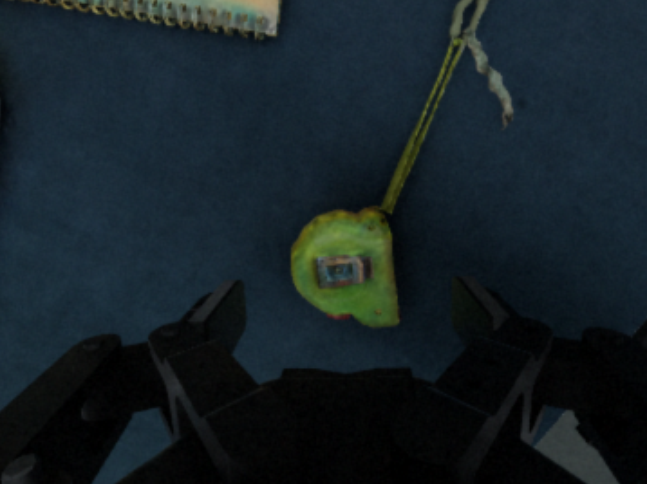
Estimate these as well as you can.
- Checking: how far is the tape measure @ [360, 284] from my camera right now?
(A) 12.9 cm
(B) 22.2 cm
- B
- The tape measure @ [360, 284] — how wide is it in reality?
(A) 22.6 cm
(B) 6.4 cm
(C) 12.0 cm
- B
